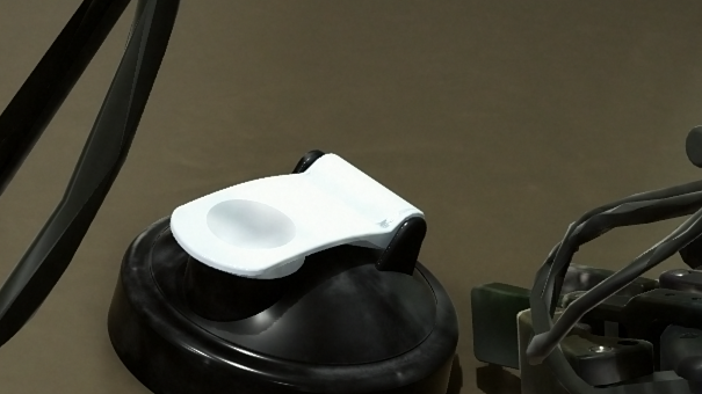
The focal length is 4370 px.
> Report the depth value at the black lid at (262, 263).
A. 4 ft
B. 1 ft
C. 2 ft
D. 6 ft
A.
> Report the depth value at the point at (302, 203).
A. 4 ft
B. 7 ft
A.
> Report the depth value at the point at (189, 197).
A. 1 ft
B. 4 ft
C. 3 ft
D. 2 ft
B.
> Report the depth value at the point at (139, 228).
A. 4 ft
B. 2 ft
A.
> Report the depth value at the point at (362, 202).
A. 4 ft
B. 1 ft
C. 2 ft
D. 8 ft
A.
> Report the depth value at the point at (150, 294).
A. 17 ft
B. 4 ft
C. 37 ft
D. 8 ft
B.
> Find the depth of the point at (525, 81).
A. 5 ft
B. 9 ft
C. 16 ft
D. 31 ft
A.
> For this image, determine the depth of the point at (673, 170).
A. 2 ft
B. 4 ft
B.
